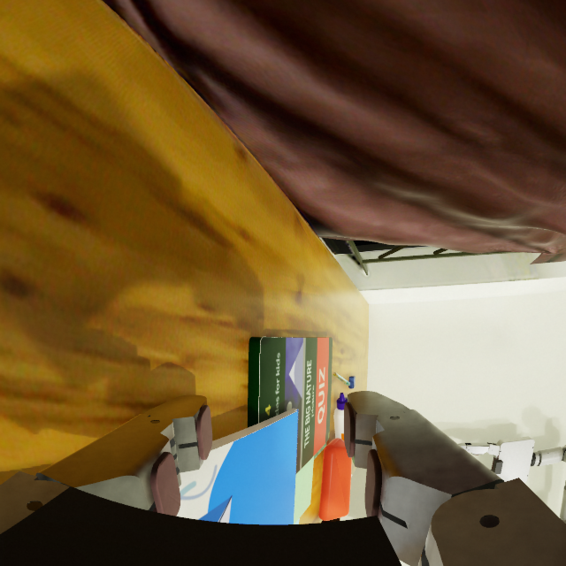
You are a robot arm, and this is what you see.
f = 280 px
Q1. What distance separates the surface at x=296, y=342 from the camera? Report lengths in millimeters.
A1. 319 mm.

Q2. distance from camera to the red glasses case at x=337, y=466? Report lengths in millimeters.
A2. 415 mm.

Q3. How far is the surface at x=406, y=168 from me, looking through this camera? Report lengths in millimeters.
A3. 255 mm.

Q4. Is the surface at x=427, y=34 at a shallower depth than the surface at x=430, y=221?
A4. Yes.

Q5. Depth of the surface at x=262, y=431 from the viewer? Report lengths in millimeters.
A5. 213 mm.

